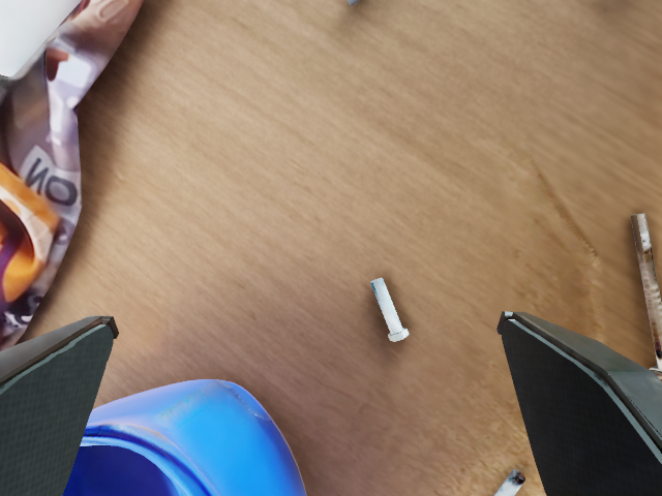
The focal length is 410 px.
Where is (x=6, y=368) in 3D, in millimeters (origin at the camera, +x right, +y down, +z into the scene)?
(-49, 18, 61)

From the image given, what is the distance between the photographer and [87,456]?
299 millimetres

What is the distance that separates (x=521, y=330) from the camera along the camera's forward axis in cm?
7.8

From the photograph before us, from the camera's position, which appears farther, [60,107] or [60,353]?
[60,107]

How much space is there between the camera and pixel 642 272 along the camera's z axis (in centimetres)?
19.9

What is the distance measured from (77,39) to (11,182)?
0.315 feet

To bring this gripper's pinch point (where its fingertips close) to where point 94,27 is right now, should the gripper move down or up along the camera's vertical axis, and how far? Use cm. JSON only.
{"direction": "up", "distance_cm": 14.5}

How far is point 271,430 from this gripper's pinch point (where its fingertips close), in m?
0.181

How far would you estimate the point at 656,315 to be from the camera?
0.197m

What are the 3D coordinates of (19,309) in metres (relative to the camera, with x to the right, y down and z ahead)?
(-0.216, 0.043, 0.281)

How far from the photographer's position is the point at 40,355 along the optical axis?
66 millimetres

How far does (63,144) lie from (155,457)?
0.194 m

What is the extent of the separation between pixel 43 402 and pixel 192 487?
0.120m

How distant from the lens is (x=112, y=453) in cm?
29.3

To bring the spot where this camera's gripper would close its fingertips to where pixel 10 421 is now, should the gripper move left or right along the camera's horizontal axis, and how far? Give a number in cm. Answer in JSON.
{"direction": "left", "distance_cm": 4.2}

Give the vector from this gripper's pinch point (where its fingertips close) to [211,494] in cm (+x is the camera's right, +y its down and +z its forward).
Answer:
(-4.5, 8.4, 7.6)

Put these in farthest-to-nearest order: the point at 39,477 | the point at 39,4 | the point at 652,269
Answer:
the point at 39,4 → the point at 652,269 → the point at 39,477

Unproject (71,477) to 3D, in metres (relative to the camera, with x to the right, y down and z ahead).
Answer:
(-0.190, 0.169, 0.298)

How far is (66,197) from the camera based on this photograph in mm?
261

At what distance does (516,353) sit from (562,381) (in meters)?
0.015

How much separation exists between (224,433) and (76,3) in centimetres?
26.3

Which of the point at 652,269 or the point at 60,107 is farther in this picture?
the point at 60,107

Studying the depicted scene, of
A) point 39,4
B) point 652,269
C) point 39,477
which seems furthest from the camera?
point 39,4

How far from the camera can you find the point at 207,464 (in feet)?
0.599

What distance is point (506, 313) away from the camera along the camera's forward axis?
0.281 feet

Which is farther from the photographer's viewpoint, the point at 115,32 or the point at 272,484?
the point at 115,32

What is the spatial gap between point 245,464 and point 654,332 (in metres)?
0.212
